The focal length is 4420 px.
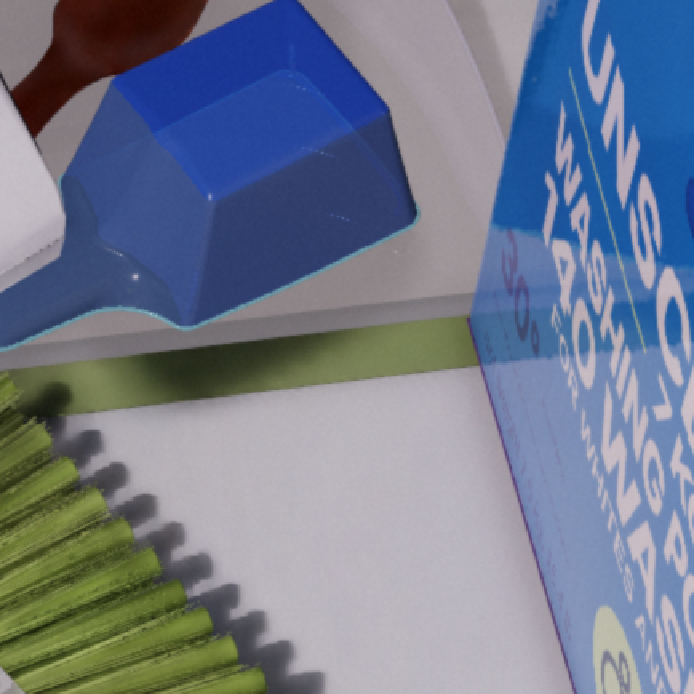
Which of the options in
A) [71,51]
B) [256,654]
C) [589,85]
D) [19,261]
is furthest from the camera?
[71,51]

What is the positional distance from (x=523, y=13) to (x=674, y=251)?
27.9 centimetres

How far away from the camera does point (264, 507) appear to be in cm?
107.4

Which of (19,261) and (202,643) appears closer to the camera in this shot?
(19,261)

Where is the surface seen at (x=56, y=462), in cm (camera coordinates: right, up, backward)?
(-6.8, -2.7, -103.5)

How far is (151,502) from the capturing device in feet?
3.518

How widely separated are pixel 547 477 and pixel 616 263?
104 mm

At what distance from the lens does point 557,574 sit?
104.6cm

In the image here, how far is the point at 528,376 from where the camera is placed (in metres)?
1.048

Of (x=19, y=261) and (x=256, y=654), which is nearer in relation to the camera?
(x=19, y=261)

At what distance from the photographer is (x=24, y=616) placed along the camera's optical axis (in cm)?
101.1

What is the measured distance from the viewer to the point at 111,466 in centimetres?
107.8

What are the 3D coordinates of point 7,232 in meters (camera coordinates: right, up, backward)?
(-0.065, 0.022, -0.845)

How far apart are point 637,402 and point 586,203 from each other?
0.052 meters

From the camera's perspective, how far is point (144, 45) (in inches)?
45.24

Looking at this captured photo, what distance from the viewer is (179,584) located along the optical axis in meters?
1.015

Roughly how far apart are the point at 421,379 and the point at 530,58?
116 mm
